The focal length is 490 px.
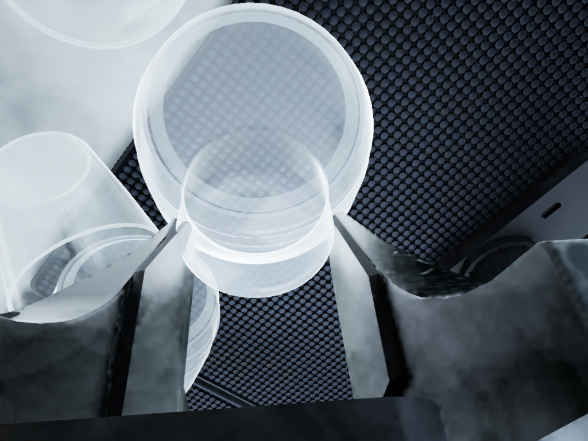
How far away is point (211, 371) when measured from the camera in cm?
43.8

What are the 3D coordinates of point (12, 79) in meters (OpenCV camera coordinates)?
(-0.178, -0.089, 0.310)

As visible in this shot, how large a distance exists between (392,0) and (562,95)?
13.1cm

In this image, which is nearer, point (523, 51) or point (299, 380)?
point (523, 51)

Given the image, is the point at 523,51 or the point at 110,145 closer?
the point at 523,51

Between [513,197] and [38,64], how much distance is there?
0.334 metres

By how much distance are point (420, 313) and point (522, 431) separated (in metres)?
0.027

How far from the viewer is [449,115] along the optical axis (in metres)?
0.324

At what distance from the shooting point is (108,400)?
0.081 metres

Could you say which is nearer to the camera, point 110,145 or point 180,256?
point 180,256

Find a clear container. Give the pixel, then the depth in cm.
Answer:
(263,82), 14.4 cm

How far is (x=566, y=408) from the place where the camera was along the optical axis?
37 millimetres

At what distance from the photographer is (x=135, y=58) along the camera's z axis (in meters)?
0.306

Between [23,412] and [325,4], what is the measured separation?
28.3 centimetres

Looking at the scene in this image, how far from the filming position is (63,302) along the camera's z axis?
84 mm

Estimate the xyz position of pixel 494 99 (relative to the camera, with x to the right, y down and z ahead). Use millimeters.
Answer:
(131, -79, 319)

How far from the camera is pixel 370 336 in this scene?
9.7 centimetres

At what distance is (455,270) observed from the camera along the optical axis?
0.364 metres
